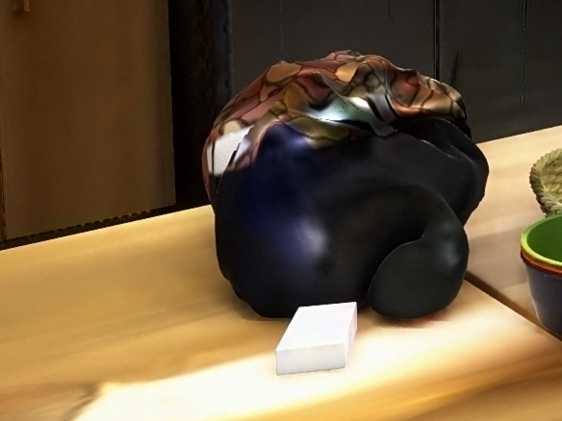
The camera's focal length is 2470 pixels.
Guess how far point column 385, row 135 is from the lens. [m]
2.07 metres.
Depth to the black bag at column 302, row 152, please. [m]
2.01 metres.
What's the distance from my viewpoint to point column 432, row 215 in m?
2.01 metres.
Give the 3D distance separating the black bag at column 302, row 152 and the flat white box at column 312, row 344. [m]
0.18 metres.
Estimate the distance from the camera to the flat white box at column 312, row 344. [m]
1.93 metres.
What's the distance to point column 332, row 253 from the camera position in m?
2.00 metres.
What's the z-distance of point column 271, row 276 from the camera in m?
2.01 metres.
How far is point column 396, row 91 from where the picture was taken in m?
2.15 metres.
